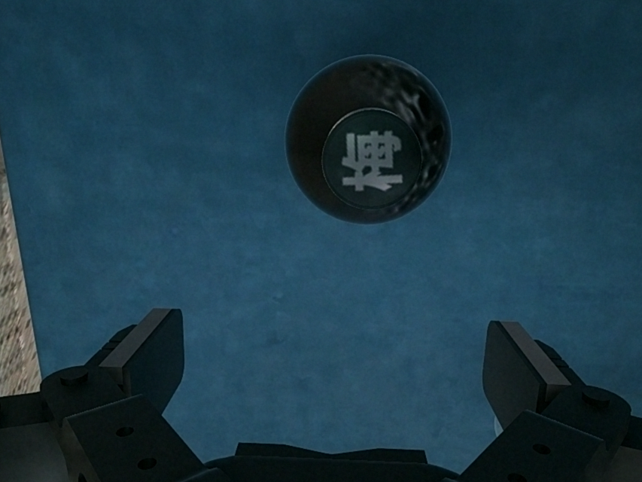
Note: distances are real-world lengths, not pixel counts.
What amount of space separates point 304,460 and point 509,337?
0.226 ft

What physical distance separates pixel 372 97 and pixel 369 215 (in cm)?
4.3

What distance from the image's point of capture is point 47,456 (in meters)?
0.098

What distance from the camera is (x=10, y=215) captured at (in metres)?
0.425

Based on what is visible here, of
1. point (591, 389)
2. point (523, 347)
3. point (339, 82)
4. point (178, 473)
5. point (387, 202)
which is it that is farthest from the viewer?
point (339, 82)

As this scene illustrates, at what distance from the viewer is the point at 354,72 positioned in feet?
0.594

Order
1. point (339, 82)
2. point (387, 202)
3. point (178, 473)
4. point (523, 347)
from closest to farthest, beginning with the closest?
point (178, 473) < point (523, 347) < point (387, 202) < point (339, 82)

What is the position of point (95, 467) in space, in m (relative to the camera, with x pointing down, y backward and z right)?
(0.030, -0.070, -0.030)

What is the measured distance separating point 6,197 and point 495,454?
0.428 meters

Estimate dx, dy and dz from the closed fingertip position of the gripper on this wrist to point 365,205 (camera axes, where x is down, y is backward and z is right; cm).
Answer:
(-3.9, -0.5, 1.0)

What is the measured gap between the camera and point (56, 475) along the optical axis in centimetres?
9.9

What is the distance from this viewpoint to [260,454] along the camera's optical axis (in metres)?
0.084

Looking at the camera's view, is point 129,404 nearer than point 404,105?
Yes

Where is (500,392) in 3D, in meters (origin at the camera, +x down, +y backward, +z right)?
(0.038, -0.131, 0.045)

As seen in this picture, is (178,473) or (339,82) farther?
(339,82)

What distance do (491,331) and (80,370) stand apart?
0.330ft

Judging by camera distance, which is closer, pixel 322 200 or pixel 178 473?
pixel 178 473

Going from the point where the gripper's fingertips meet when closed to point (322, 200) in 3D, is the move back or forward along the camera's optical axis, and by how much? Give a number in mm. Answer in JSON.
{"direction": "forward", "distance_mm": 42}

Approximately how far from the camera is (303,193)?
0.660 feet

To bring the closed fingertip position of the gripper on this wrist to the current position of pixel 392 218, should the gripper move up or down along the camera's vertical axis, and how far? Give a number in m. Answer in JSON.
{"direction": "up", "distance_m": 0.037}

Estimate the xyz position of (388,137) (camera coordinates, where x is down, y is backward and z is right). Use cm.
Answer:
(-3.0, -15.1, 2.0)

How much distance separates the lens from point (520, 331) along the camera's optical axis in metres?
0.132

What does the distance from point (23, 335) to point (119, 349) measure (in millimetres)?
523

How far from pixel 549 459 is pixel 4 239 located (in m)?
0.466

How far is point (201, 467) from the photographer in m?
0.070

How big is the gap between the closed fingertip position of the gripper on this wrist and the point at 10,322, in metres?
0.478

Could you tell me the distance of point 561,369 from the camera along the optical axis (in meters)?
0.121
